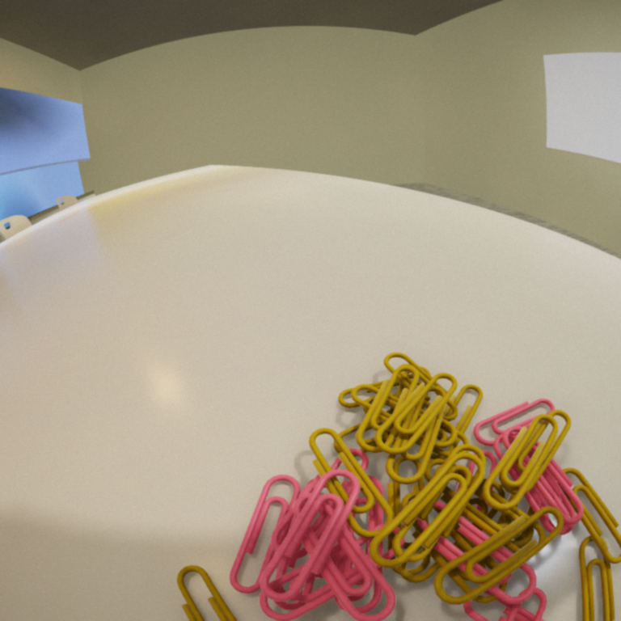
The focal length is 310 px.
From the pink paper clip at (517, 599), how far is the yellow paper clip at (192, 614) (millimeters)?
57 millimetres
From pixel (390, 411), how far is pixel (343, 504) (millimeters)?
31 millimetres
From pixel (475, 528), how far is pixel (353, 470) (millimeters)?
28 millimetres
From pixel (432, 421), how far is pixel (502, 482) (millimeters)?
22 millimetres
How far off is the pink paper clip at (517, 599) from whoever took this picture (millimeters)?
28 millimetres
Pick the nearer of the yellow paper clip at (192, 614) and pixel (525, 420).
The yellow paper clip at (192, 614)
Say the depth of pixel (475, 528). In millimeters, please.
42 millimetres
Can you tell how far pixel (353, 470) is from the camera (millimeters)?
58 millimetres
